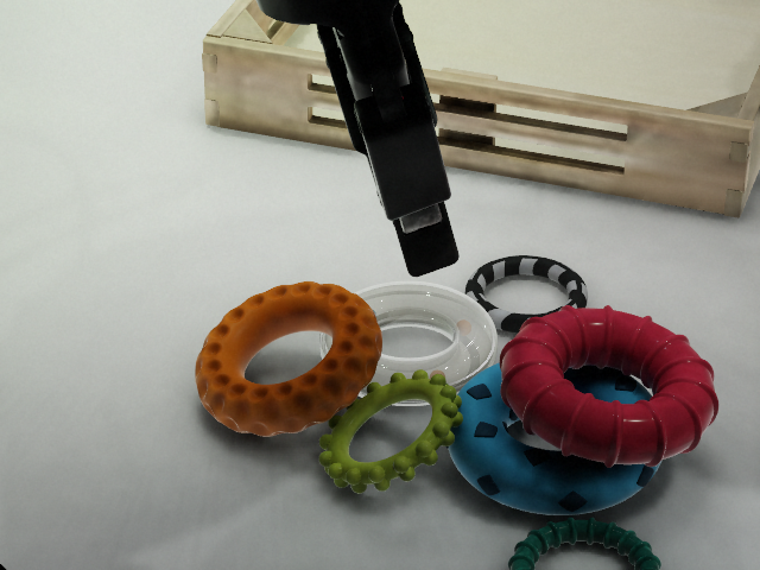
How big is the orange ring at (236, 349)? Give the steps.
True size ≈ 8.7 cm
Opposite edges: (198, 394), (377, 324)
Size in pixels = √((377 − 198)² + (394 − 324)²) = 192 px
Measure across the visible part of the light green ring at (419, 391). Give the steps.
True size ≈ 6.6 cm
Opposite edges: (334, 483), (447, 384)
Size in pixels = √((447 − 334)² + (483 − 384)²) = 150 px
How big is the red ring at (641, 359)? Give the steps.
True size ≈ 9.6 cm
Opposite edges: (499, 357), (717, 415)
Size in pixels = √((717 − 499)² + (415 − 357)²) = 226 px
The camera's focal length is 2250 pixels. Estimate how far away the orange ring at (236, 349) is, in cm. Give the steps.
Distance = focal length × true size ÷ size in pixels = 2250 × 8.7 ÷ 192 = 102.0 cm
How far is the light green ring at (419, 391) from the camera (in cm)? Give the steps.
Distance = focal length × true size ÷ size in pixels = 2250 × 6.6 ÷ 150 = 99.0 cm
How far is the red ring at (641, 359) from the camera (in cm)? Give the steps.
Distance = focal length × true size ÷ size in pixels = 2250 × 9.6 ÷ 226 = 95.6 cm
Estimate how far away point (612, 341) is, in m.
1.00
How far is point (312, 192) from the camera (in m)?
1.19
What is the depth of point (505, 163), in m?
1.20
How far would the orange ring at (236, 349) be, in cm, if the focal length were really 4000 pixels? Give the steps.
Distance = focal length × true size ÷ size in pixels = 4000 × 8.7 ÷ 192 = 181.2 cm
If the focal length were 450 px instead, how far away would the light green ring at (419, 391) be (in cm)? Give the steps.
Distance = focal length × true size ÷ size in pixels = 450 × 6.6 ÷ 150 = 19.8 cm
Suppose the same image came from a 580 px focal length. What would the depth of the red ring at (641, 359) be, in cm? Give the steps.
Distance = focal length × true size ÷ size in pixels = 580 × 9.6 ÷ 226 = 24.6 cm
